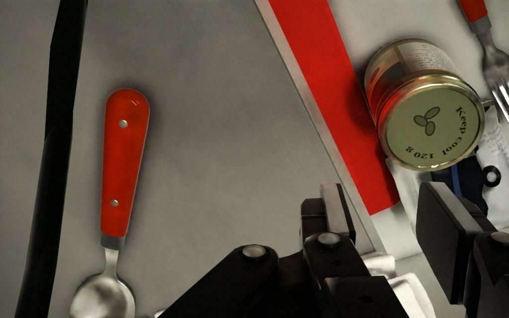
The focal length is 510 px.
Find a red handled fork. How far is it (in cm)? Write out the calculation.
Pixel: (494, 63)
Edge pixels: (483, 61), (506, 53)
Apparent span = √((506 - 483)² + (61 - 53)²) = 24 px
Real span ≈ 1.9 cm
Depth = focal length × real span / apparent span = 510 × 1.9 / 24 = 40.4 cm
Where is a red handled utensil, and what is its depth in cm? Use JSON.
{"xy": [110, 299], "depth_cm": 32.9}
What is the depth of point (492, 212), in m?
0.429
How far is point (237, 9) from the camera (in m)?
0.226
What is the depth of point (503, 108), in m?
0.435
